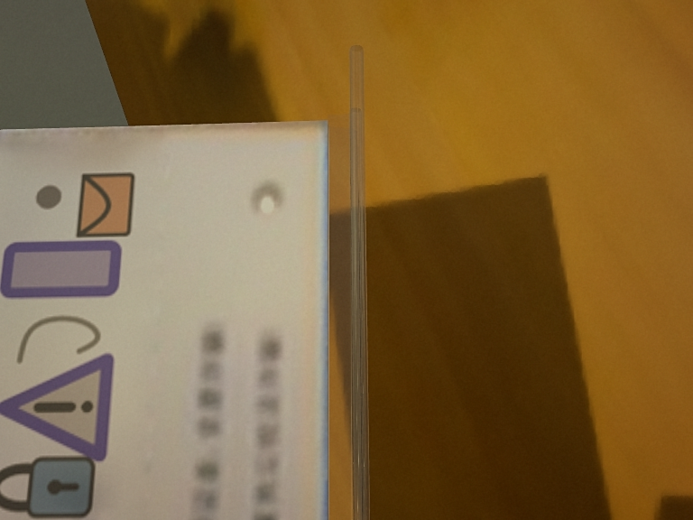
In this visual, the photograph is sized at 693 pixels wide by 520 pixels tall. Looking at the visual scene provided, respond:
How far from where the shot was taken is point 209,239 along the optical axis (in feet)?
0.425

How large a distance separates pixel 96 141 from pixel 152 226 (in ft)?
0.063

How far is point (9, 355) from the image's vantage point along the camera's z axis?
0.412ft

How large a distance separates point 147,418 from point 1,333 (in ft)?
0.093

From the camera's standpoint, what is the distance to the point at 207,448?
12.0 cm

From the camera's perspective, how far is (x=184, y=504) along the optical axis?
4.65 inches

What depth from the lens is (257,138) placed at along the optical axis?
5.28 inches

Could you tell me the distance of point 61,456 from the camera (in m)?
0.121

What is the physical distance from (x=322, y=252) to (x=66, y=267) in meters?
0.042

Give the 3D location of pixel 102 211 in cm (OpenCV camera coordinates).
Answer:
(-4.1, -0.8, 13.2)

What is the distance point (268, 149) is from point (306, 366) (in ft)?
0.124

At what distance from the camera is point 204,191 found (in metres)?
0.132

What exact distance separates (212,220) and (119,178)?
0.059 feet

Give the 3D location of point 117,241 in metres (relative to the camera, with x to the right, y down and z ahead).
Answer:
(-0.038, -0.003, 0.130)

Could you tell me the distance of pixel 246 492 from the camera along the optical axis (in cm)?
11.8

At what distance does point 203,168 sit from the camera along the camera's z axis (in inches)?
5.24

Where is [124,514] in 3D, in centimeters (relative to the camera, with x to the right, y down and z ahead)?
(-3.3, 3.8, 11.8)
